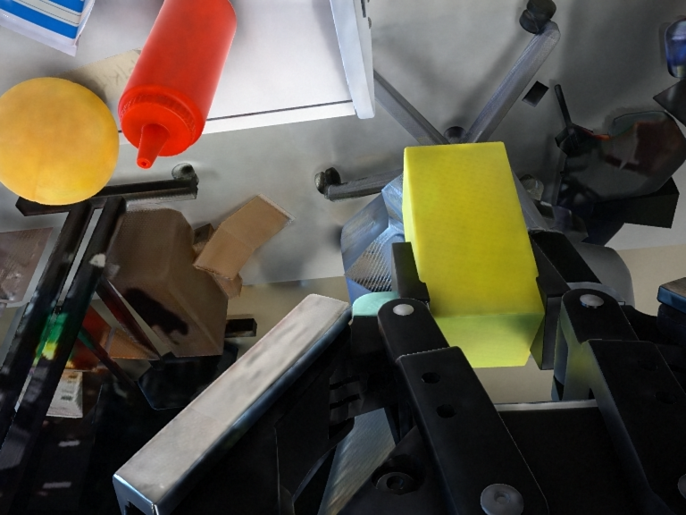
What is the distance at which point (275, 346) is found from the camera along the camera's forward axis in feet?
0.358

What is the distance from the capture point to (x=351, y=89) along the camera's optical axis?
28.7 cm

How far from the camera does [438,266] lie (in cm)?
14.7

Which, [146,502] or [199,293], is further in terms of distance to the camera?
[199,293]

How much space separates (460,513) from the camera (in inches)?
2.89

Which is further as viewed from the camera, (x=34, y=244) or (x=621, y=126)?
(x=34, y=244)

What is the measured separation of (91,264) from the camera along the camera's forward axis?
1.331 m

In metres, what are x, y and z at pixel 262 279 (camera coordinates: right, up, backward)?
(-0.268, -0.073, -1.917)

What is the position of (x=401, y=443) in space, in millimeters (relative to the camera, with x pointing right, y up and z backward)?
(10, -31, -95)

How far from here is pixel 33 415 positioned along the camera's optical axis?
3.678 ft

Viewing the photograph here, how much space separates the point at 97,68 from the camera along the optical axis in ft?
1.041

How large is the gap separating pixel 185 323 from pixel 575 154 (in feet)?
3.642

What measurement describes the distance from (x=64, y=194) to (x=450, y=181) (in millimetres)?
230

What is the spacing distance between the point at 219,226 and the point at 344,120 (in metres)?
0.524

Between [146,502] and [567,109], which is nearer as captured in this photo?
[146,502]

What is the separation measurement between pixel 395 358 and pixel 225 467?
0.038 meters

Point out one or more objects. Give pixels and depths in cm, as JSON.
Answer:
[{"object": "yellow block", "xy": [490, 253], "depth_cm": 14.8}, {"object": "yellow ball", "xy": [46, 113], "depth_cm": 28.8}, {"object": "red squeeze bottle", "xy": [202, 31], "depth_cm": 25.7}]

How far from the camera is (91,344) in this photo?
1.483 meters
